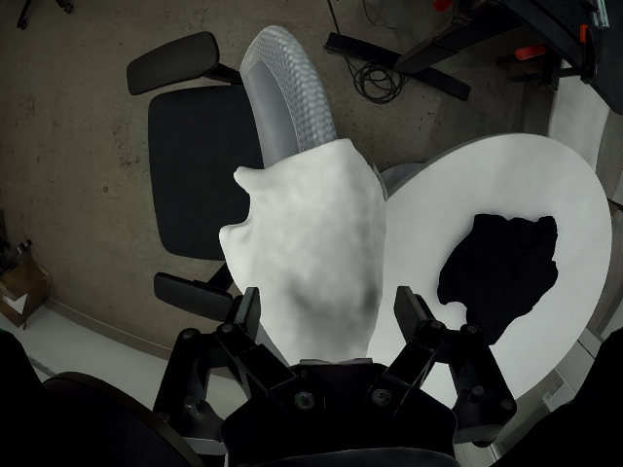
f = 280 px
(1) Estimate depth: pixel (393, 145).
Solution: 1.082 m
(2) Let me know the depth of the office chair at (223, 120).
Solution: 0.655 m
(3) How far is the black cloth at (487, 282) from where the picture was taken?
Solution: 0.414 m
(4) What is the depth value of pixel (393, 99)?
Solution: 1.013 m
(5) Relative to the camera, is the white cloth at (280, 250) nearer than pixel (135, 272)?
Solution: yes
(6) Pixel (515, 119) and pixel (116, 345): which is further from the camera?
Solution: pixel (116, 345)
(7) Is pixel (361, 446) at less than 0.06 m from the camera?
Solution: no
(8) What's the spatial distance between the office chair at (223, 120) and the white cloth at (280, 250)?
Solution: 0.594 m
